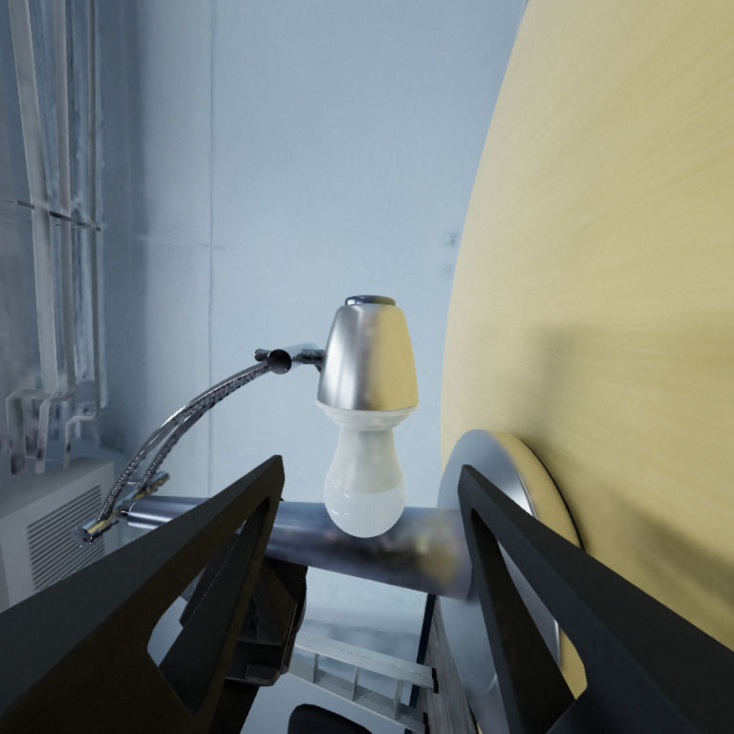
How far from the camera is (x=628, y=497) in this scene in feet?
0.305

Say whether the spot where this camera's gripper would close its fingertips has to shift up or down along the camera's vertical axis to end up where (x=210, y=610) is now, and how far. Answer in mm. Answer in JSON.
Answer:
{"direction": "down", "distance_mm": 27}

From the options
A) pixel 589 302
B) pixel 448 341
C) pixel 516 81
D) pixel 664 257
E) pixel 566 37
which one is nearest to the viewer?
pixel 664 257

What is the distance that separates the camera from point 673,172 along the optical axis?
0.090m

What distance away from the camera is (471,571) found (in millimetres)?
145

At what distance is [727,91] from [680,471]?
4.42 inches

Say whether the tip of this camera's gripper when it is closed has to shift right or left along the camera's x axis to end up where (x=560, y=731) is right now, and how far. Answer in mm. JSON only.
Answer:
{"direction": "right", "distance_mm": 35}

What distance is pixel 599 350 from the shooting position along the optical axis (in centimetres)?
11.2

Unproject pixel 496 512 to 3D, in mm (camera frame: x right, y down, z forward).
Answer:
(36, 41, 74)

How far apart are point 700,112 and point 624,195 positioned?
0.086 ft

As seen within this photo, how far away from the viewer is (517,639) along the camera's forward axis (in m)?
0.071

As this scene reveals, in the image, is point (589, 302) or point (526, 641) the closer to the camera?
point (526, 641)

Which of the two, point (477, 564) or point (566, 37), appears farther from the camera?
point (566, 37)

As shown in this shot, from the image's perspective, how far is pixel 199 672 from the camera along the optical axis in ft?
0.220

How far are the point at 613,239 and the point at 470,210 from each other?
243 mm

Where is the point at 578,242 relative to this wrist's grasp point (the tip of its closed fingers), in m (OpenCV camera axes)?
(0.103, -0.104, 0.025)

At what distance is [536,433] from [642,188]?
4.52 inches

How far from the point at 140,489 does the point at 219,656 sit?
0.536 feet

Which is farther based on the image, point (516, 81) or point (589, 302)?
point (516, 81)

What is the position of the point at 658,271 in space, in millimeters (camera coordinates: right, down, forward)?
(100, -33, 91)

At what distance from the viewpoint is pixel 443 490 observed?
20.9 cm

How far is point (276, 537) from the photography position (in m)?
0.155

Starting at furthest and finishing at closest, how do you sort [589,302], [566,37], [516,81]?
1. [516,81]
2. [566,37]
3. [589,302]

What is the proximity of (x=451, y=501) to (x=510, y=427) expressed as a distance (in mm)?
67

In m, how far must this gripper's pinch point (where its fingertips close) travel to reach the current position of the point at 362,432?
0.033

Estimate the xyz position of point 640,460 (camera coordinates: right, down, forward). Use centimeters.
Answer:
(9.3, 3.2, 9.0)

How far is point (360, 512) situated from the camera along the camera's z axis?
0.133 meters
